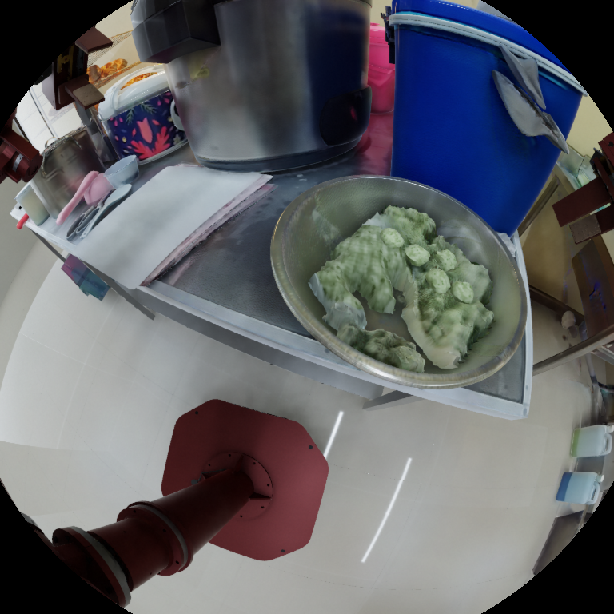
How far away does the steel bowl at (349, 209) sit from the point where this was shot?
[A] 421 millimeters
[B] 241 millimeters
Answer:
B
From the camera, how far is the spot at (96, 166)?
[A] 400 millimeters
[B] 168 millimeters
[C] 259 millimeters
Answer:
A
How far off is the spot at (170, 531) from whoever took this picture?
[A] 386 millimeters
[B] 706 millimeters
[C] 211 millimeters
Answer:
C
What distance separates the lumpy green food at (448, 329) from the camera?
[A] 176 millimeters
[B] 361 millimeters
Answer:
A
